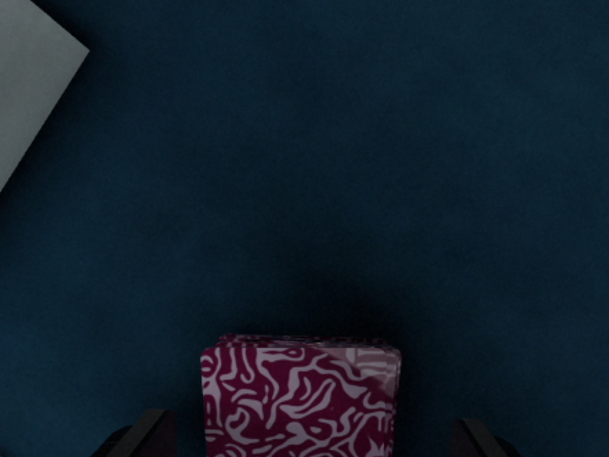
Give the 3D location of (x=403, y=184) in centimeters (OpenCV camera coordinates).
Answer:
(3.1, -1.1, 16.8)

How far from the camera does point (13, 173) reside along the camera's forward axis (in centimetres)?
17.2

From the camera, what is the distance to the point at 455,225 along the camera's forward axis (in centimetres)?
16.8

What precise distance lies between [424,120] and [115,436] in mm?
127

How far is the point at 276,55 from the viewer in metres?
0.17

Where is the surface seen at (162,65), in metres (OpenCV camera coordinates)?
(-0.041, -0.044, 0.170)

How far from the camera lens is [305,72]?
16.9 centimetres

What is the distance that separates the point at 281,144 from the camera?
0.17 metres

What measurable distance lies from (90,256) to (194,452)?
75 millimetres

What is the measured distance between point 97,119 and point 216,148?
0.119 feet

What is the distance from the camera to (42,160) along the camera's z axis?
172 millimetres

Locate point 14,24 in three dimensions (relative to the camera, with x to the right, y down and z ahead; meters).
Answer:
(-0.065, -0.043, 0.134)

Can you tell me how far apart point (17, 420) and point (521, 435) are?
0.18m

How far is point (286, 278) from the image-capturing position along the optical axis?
6.71 inches

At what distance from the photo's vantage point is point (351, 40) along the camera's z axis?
168 millimetres

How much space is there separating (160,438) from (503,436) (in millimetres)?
117

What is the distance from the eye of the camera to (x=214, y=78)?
17.0cm
